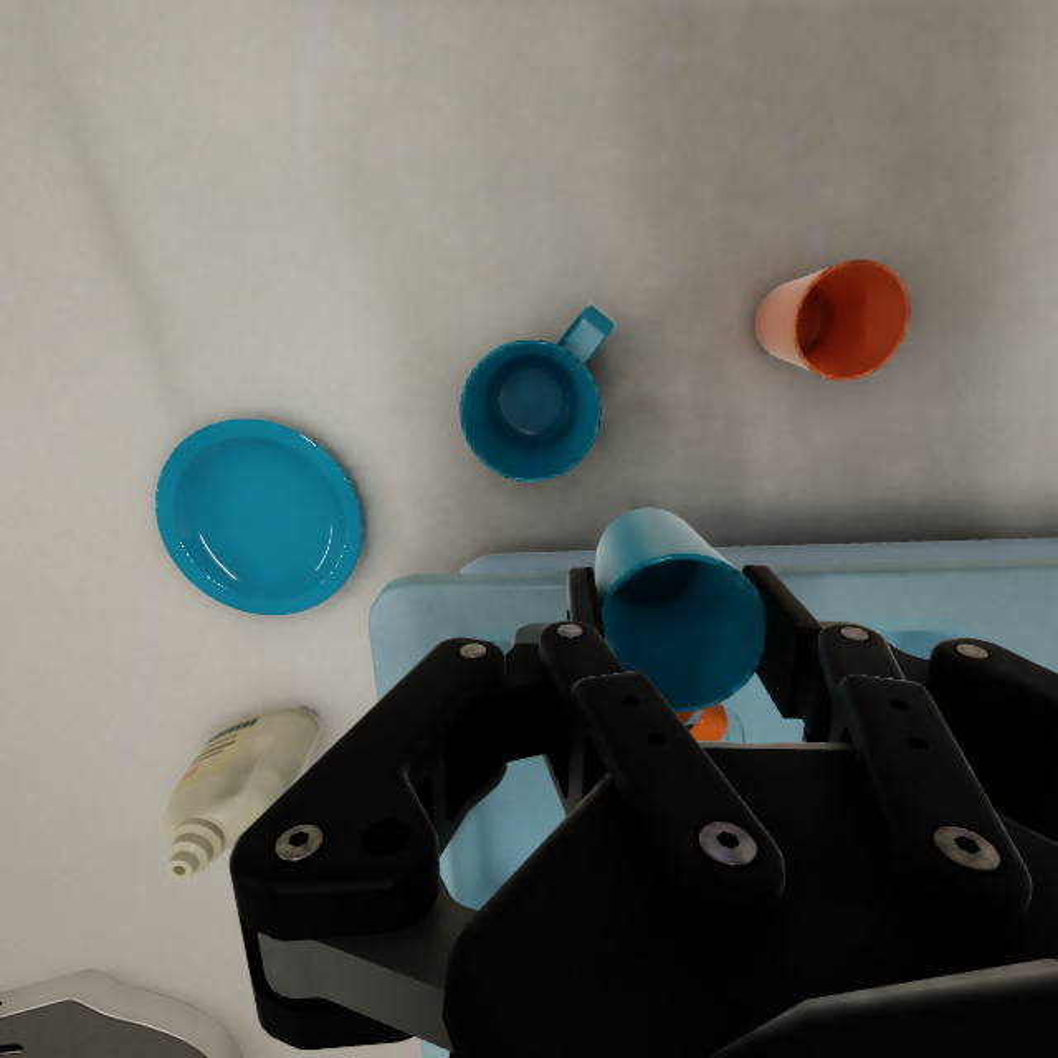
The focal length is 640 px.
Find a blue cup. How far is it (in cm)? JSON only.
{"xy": [552, 427], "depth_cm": 29.2}
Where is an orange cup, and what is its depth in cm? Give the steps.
Pixel: (860, 305)
Endpoints: (767, 351), (909, 298)
Apparent span = √((909 - 767)² + (351 - 298)²) = 152 px
Real span ≈ 5.6 cm
Distance = focal length × real span / apparent span = 640 × 5.6 / 152 = 23.6 cm
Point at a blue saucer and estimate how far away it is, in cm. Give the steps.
Pixel: (250, 529)
Endpoints: (183, 441), (335, 593)
Apparent span = √((335 - 183)² + (593 - 441)²) = 215 px
Real span ≈ 9.7 cm
Distance = focal length × real span / apparent span = 640 × 9.7 / 215 = 28.9 cm
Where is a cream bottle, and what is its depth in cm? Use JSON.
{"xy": [235, 789], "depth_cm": 29.1}
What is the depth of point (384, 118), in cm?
25.7
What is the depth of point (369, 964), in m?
0.069
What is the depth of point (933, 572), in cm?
22.6
